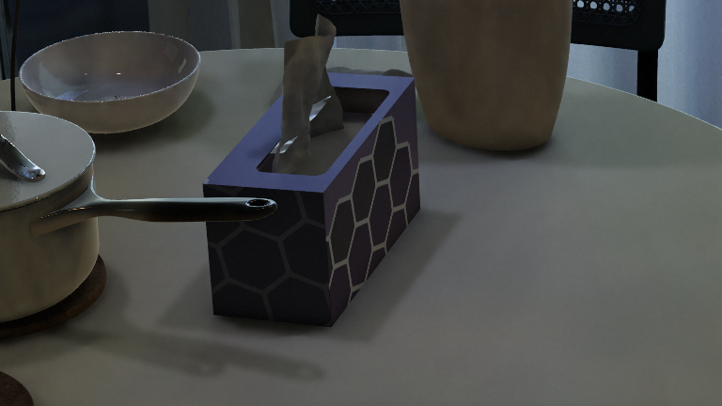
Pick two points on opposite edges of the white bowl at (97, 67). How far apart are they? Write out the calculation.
Real size ≈ 17.5 cm
Opposite edges: (19, 82), (195, 82)
Size in the image = 195 - 19 = 176 px
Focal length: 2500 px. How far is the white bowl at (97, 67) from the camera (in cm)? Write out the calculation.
Depth = focal length · real size / size in the image = 2500 · 17.5 / 176 = 248.6 cm
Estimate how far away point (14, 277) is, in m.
2.034
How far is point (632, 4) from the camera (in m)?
2.919
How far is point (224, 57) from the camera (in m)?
2.589
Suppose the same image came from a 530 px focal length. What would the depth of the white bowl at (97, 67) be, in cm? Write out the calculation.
Depth = focal length · real size / size in the image = 530 · 17.5 / 176 = 52.7 cm
